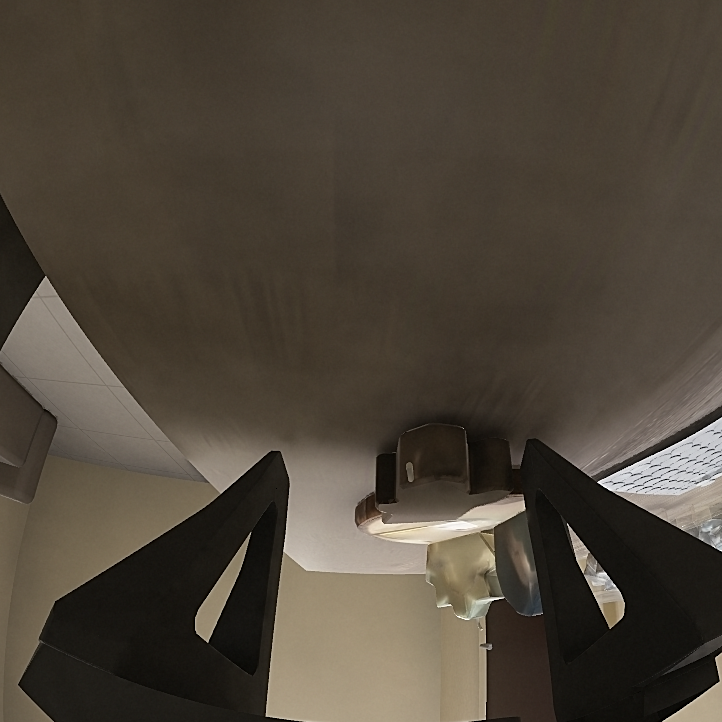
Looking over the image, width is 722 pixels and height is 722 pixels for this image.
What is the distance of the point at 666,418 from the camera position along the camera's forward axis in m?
0.104

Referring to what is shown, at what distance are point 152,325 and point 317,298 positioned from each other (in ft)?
0.124

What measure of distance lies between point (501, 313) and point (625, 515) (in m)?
0.046

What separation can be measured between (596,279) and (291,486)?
0.140m

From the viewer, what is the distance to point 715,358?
77 millimetres

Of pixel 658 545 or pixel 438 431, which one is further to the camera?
pixel 438 431

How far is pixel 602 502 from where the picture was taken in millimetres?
64

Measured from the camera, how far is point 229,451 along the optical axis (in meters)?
0.131

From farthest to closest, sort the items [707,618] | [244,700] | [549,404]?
[549,404]
[244,700]
[707,618]

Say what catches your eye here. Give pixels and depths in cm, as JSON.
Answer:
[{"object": "brown candle", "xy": [404, 477], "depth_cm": 9.9}, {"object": "pale green candle", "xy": [468, 569], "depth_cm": 17.7}]

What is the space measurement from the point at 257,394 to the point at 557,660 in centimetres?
10.4

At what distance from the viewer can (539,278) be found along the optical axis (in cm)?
6.2

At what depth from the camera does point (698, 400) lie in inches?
3.73

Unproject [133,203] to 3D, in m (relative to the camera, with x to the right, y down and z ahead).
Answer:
(-0.036, -0.025, 0.051)

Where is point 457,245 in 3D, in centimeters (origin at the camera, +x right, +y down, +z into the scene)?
(1.5, -1.8, 5.8)

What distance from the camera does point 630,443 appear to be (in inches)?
4.74

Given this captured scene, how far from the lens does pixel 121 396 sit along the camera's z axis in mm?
1653

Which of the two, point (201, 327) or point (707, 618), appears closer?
point (707, 618)
